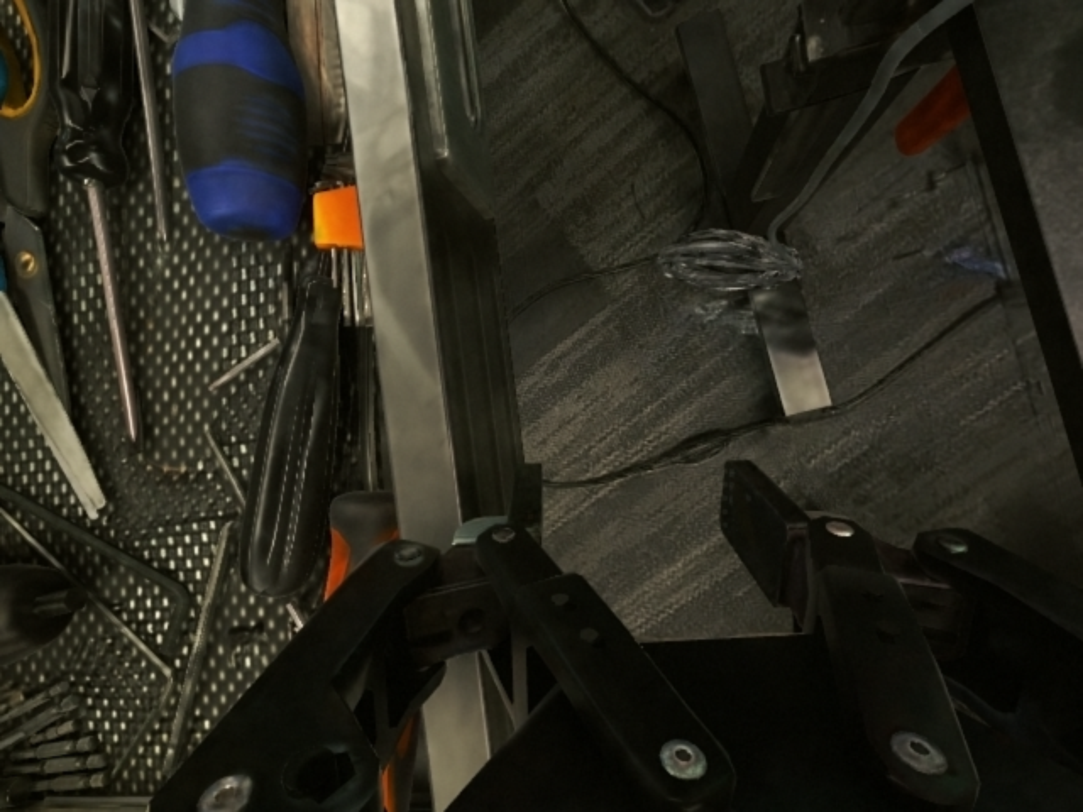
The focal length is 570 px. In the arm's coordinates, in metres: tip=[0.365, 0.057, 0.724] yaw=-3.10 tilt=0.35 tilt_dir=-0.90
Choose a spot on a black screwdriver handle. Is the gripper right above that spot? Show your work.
Black screwdriver handle: at (285, 565)
Going straight down, the gripper lands at: (645, 415)
Gap right in the image: about -0.109 m
Gap up in the image: about -0.024 m
Image right, in the arm's axes = (cos(yaw), sin(yaw)) = (cos(-3.10), sin(-3.10)) = (-0.999, -0.042)
Image up, in the arm's axes = (-sin(yaw), cos(yaw)) = (0.042, -0.999)
Move = gap right * image right + gap up * image up = -0.109 * (-0.999, -0.042) + (-0.024) * (0.042, -0.999) = (0.108, 0.029) m
Goal = tip + move = (0.365, 0.057) + (0.108, 0.029) = (0.473, 0.086) m
Length of the move = sqrt(0.108^2 + 0.029^2) = 0.112 m
Lined up (within 0.02 m)? 0.112 >= 0.02, so no
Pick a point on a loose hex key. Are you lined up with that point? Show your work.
Loose hex key: at (222, 550)
Going straight down, the gripper lands at: (645, 415)
Gap right in the image: about -0.146 m
Gap up in the image: about -0.026 m
Image right, in the arm's axes = (cos(yaw), sin(yaw)) = (cos(-3.10), sin(-3.10)) = (-0.999, -0.042)
Image up, in the arm's axes = (-sin(yaw), cos(yaw)) = (0.042, -0.999)
Move = gap right * image right + gap up * image up = -0.146 * (-0.999, -0.042) + (-0.026) * (0.042, -0.999) = (0.145, 0.032) m
Goal = tip + move = (0.365, 0.057) + (0.145, 0.032) = (0.510, 0.089) m
Length of the move = sqrt(0.145^2 + 0.032^2) = 0.148 m
Lined up (within 0.02 m)? 0.148 >= 0.02, so no
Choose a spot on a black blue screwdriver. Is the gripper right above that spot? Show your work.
Black blue screwdriver: at (219, 129)
Going straight down, the gripper lands at: (645, 415)
Gap right in the image: about -0.118 m
Gap up in the image: about 0.108 m
Image right, in the arm's axes = (cos(yaw), sin(yaw)) = (cos(-3.10), sin(-3.10)) = (-0.999, -0.042)
Image up, in the arm's axes = (-sin(yaw), cos(yaw)) = (0.042, -0.999)
Move = gap right * image right + gap up * image up = -0.118 * (-0.999, -0.042) + 0.108 * (0.042, -0.999) = (0.122, -0.103) m
Goal = tip + move = (0.365, 0.057) + (0.122, -0.103) = (0.487, -0.046) m
Length of the move = sqrt(0.122^2 + (-0.103)^2) = 0.160 m
Lined up (within 0.02 m)? 0.160 >= 0.02, so no
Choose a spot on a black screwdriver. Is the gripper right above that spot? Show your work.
Black screwdriver: at (97, 51)
Going straight down, the gripper lands at: (645, 415)
Gap right in the image: about -0.178 m
Gap up in the image: about 0.150 m
Image right, in the arm's axes = (cos(yaw), sin(yaw)) = (cos(-3.10), sin(-3.10)) = (-0.999, -0.042)
Image up, in the arm's axes = (-sin(yaw), cos(yaw)) = (0.042, -0.999)
Move = gap right * image right + gap up * image up = -0.178 * (-0.999, -0.042) + 0.150 * (0.042, -0.999) = (0.184, -0.142) m
Goal = tip + move = (0.365, 0.057) + (0.184, -0.142) = (0.549, -0.085) m
Length of the move = sqrt(0.184^2 + (-0.142)^2) = 0.232 m
Lined up (within 0.02 m)? 0.232 >= 0.02, so no
